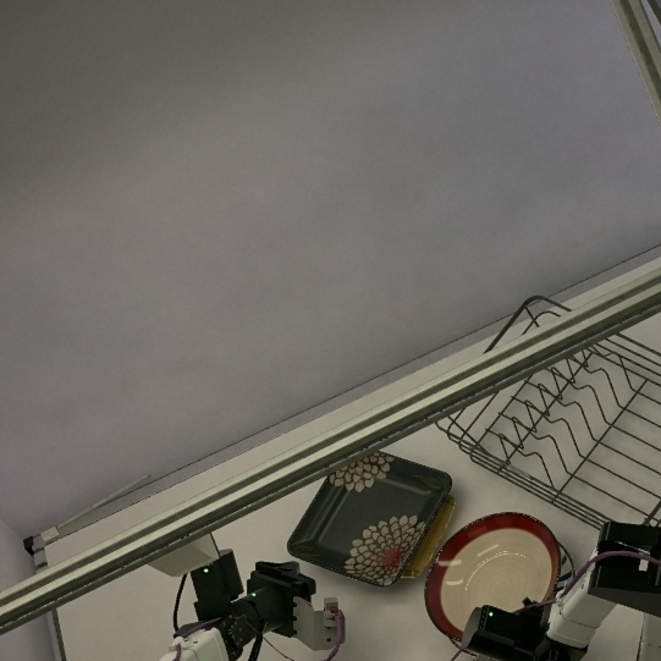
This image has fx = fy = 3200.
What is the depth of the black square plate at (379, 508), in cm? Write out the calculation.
True size ~ 19.5 cm
Edges: (336, 572), (402, 458)
Size in pixels = sqrt((402 - 336)**2 + (572 - 458)**2) = 132 px
Depth = focal length * true size / size in pixels = 3200 * 19.5 / 132 = 472.7 cm
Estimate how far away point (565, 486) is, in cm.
443.6
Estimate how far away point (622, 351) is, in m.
4.557
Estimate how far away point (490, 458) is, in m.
4.541
